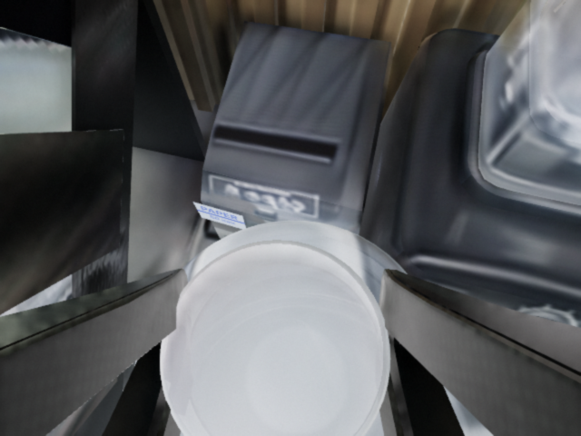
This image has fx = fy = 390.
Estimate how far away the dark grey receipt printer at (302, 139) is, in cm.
27.5
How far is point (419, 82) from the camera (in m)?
0.244
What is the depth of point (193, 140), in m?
0.374
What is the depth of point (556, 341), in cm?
3.4
